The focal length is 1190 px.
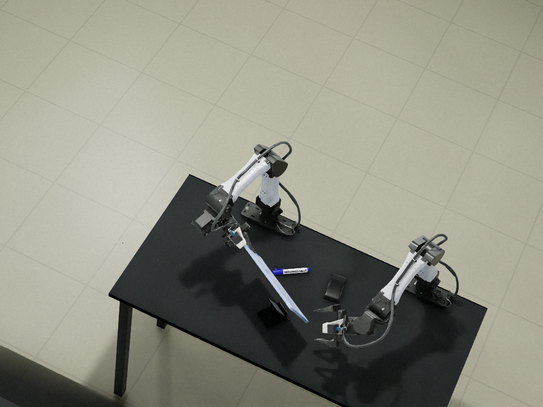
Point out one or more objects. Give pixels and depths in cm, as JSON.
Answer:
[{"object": "black eraser", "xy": [334, 285], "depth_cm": 422.8}, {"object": "small white whiteboard", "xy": [273, 279], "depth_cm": 402.7}, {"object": "black stand", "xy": [272, 313], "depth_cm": 411.4}]

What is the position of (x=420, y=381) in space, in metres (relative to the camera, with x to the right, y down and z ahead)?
(0.509, 0.608, 4.065)

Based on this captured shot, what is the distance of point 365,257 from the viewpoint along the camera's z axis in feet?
14.29

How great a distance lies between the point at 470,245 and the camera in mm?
5409

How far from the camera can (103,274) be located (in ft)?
16.53

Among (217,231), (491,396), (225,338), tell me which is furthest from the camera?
(491,396)

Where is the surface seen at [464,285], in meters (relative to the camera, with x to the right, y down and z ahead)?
(0.851, 0.362, 5.266)

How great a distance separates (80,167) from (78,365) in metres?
1.02

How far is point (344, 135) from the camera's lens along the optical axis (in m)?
5.71

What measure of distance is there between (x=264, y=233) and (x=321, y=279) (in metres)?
0.27

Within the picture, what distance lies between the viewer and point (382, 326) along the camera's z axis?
164.63 inches

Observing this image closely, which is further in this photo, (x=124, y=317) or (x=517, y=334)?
(x=517, y=334)

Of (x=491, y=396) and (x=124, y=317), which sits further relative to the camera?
(x=491, y=396)

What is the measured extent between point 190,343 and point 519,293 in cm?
149.3

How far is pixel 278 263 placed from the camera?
4.28 meters

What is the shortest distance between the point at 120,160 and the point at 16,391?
124.8 centimetres

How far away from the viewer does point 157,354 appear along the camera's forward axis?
4840 mm

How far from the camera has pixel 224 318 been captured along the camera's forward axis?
13.490 ft
